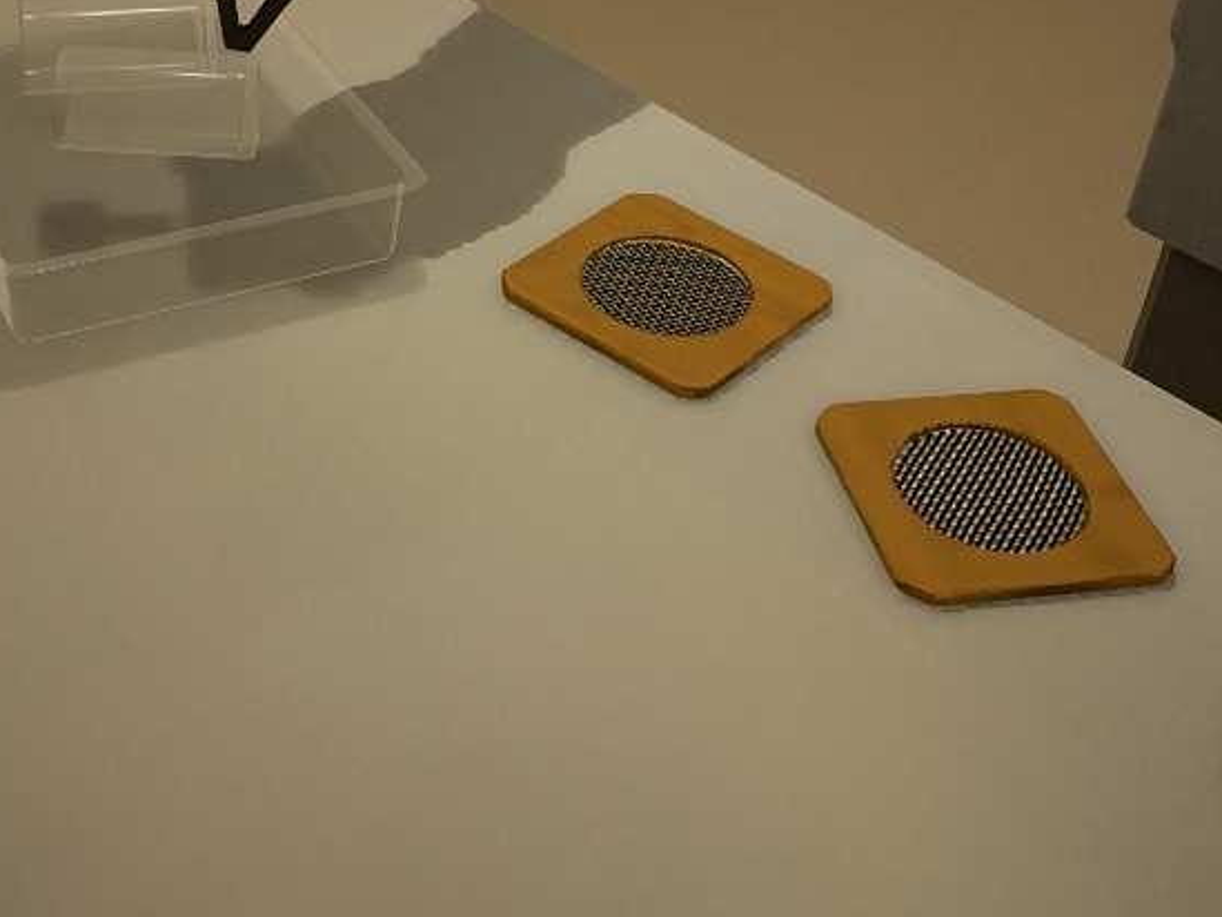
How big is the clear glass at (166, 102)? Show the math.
Physical span ≈ 12.1 cm
Edge pixels: (51, 96), (260, 107)
Span in the image = √((260 - 51)² + (107 - 96)²) = 209 px
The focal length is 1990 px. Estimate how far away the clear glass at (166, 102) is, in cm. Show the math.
Distance from the camera = focal length · physical span / span in the image = 1990 · 12.1 / 209 = 115.2 cm
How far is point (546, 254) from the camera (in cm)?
113.7
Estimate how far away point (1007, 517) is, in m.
0.988
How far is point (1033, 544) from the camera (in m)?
0.973
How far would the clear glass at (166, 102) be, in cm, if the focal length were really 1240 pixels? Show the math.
Distance from the camera = focal length · physical span / span in the image = 1240 · 12.1 / 209 = 71.8 cm
